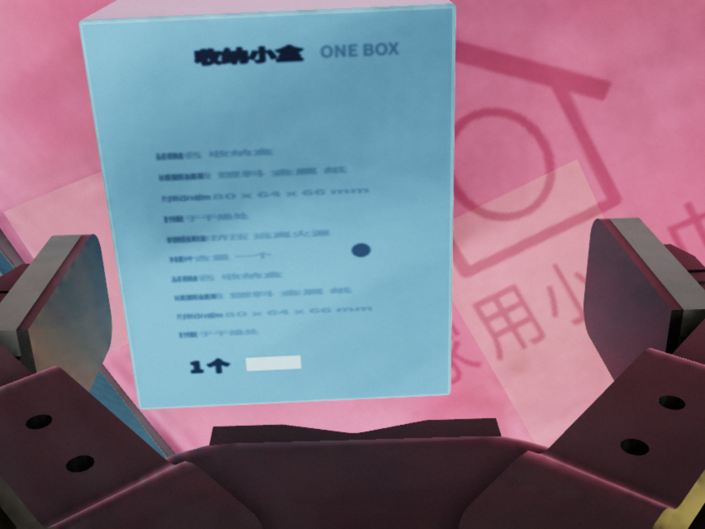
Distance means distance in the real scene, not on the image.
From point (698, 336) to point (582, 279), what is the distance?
163mm

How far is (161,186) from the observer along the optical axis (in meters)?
0.17

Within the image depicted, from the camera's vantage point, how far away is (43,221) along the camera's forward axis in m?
0.25

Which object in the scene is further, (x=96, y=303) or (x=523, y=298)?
(x=523, y=298)

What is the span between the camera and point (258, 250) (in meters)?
0.18

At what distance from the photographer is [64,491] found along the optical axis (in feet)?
0.24

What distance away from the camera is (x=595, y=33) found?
0.23m

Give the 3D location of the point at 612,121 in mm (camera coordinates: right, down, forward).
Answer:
(74, -41, 246)

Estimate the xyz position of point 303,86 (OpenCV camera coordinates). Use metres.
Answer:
(-0.009, -0.034, 0.165)

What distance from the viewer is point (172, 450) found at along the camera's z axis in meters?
0.28

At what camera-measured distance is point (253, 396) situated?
0.19m

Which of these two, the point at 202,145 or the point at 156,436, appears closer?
the point at 202,145

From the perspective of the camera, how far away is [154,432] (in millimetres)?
278

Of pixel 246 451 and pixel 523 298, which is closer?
pixel 246 451

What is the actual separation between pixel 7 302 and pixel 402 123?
0.271 feet

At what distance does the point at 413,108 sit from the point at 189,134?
0.145 feet

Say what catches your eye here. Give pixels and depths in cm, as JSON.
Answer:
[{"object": "light blue cube", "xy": [316, 244], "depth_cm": 17.8}]
